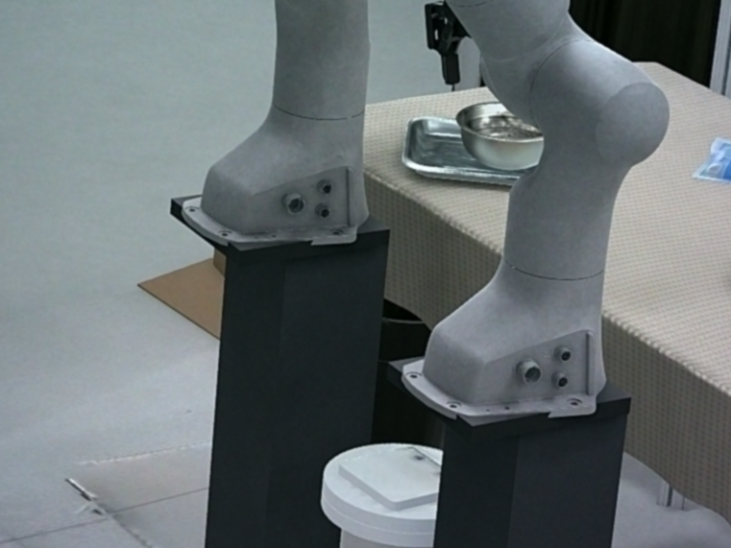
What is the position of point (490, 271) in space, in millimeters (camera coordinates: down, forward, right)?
(-3, 4180, 149)

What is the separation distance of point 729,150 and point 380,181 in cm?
47.8

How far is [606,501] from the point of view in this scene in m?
3.814

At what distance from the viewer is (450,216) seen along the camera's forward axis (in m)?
4.244

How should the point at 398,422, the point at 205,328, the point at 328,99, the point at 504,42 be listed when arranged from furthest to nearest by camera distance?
the point at 205,328 → the point at 398,422 → the point at 328,99 → the point at 504,42

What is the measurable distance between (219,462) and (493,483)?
0.628 meters

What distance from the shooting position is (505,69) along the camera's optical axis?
3.623 meters

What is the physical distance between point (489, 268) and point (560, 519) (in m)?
0.482

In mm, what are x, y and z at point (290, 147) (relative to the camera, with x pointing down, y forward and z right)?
(-148, 4084, -87)

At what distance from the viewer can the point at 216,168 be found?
13.504 feet

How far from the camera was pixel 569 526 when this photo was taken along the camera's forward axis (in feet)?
12.464

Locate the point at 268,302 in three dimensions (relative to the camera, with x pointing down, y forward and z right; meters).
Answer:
(0.034, 4.151, -0.115)

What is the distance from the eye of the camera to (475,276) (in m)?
4.212

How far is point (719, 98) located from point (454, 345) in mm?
1138

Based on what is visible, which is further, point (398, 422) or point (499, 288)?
point (398, 422)

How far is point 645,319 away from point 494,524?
0.359 m

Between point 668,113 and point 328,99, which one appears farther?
point 328,99

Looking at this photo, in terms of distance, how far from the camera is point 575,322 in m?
3.707

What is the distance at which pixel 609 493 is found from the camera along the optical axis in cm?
381.2

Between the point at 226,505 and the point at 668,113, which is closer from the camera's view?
the point at 668,113

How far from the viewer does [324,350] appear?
13.711ft

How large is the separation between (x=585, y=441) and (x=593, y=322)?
137 millimetres

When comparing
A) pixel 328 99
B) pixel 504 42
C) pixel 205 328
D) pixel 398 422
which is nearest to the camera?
pixel 504 42
